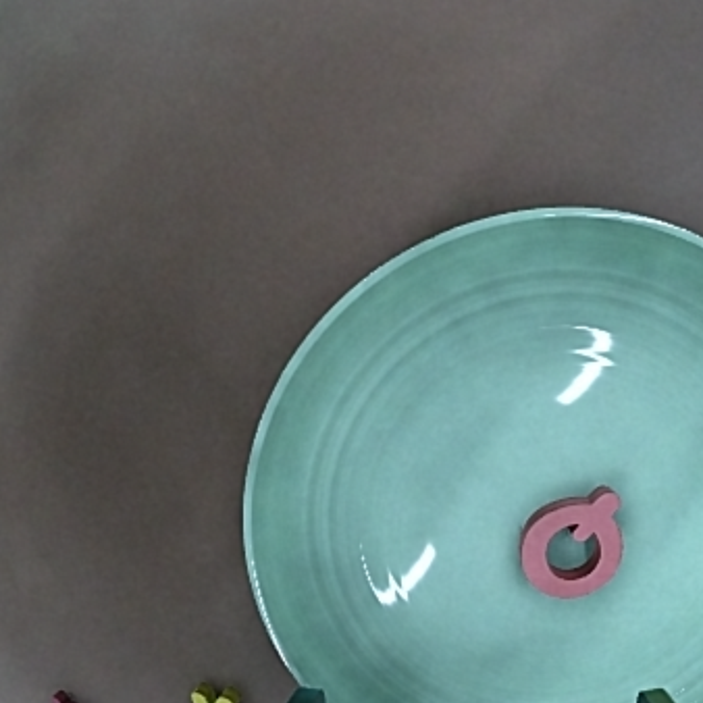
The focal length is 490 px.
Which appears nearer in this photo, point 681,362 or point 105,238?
point 681,362

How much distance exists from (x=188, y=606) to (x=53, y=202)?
18.8 centimetres

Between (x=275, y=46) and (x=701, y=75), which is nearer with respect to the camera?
(x=701, y=75)

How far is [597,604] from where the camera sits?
0.435 feet

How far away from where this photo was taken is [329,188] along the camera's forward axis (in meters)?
0.164

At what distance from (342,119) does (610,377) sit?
0.128m

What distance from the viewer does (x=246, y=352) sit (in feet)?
0.559

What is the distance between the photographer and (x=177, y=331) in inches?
7.01

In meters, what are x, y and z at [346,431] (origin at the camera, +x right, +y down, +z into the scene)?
(-0.002, 0.025, 0.153)

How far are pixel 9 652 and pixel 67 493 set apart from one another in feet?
0.493

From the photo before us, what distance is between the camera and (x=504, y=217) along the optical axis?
4.72 inches

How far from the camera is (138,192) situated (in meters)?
0.185

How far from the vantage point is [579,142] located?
0.469 ft

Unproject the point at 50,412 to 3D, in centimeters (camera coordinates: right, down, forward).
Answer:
(-14.0, 2.3, 19.7)

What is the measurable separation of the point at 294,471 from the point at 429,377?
51 mm

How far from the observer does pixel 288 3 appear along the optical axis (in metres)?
0.172

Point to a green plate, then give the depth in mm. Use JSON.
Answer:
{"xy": [502, 315], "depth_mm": 143}

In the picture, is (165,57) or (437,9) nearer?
(437,9)
